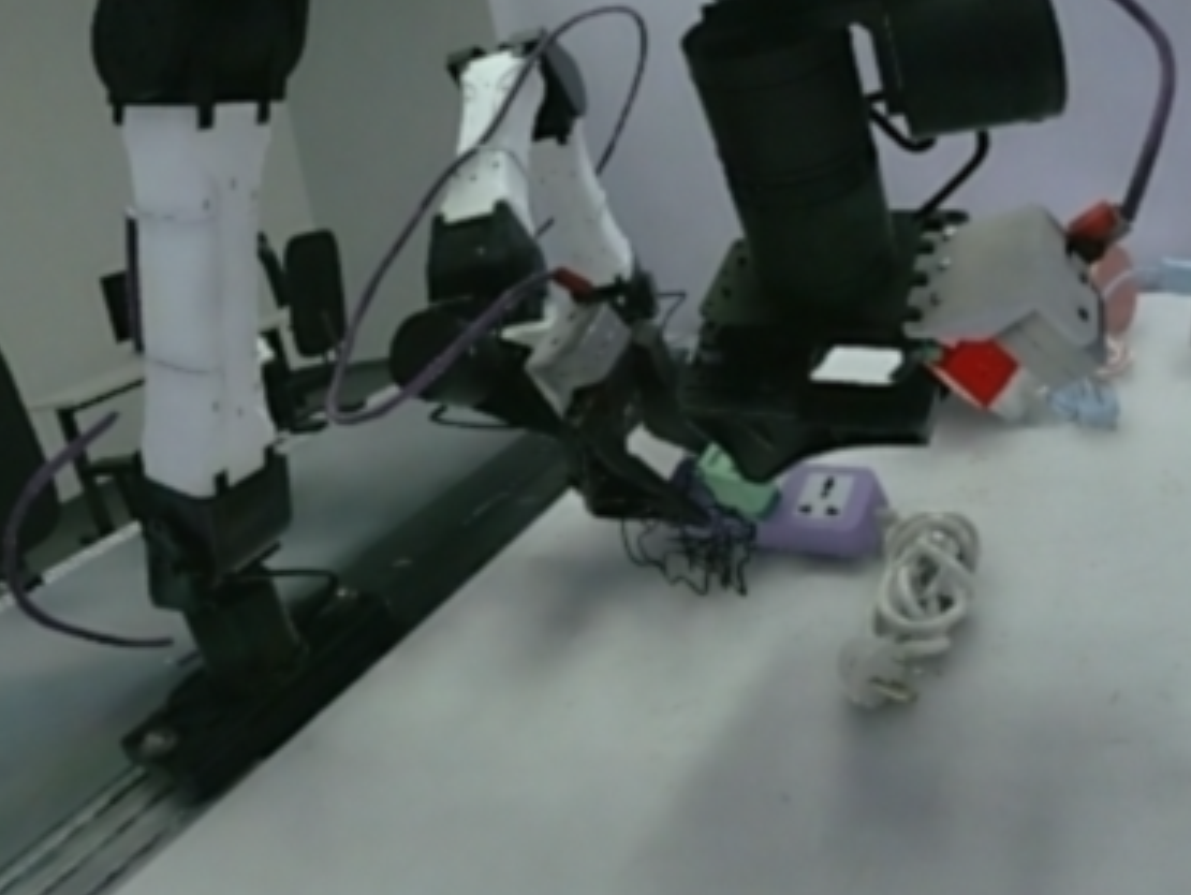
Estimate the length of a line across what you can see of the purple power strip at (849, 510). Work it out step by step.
Physical span ~ 7.6 cm
Endpoints: (779, 502), (894, 516)
Apparent span = sqrt((894 - 779)**2 + (516 - 502)**2) = 116 px
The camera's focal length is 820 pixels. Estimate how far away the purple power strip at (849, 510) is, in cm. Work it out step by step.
Depth = focal length * physical span / apparent span = 820 * 7.6 / 116 = 53.7 cm
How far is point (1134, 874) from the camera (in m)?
0.22
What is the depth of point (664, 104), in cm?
116.0
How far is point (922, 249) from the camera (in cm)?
30.1
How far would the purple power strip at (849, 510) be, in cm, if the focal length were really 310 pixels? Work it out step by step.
Depth = focal length * physical span / apparent span = 310 * 7.6 / 116 = 20.3 cm
